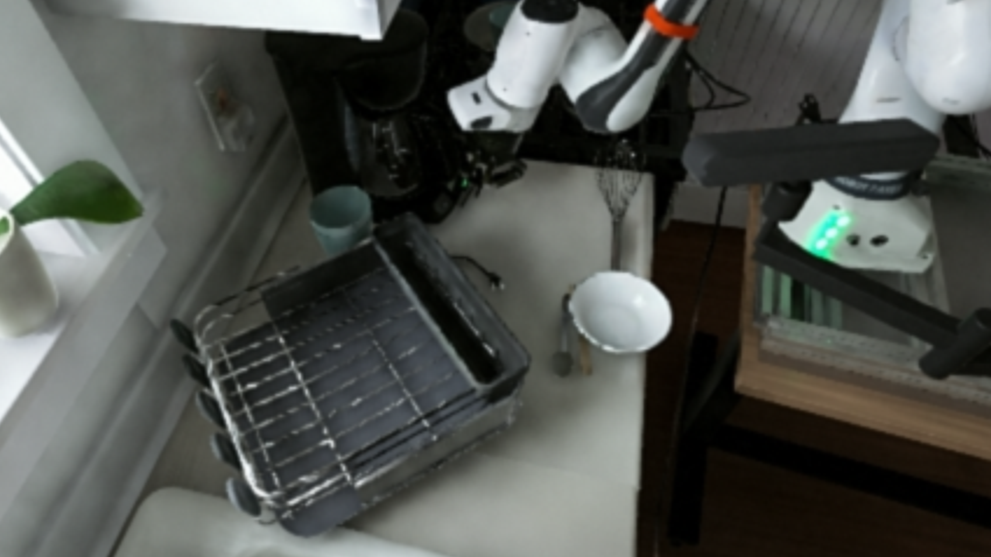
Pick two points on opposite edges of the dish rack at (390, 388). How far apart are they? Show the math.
Actual size: about 32.5 cm
Opposite edges: (303, 268), (399, 489)
Apparent size = sqrt((399 - 303)^2 + (489 - 268)^2) = 241 px
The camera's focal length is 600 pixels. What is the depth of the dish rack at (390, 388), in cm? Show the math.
Distance = focal length * actual size / apparent size = 600 * 32.5 / 241 = 80.9 cm
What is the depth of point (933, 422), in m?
0.85
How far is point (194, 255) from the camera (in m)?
0.87
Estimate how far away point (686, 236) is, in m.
2.13
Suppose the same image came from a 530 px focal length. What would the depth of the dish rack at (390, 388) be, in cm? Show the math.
Distance = focal length * actual size / apparent size = 530 * 32.5 / 241 = 71.5 cm
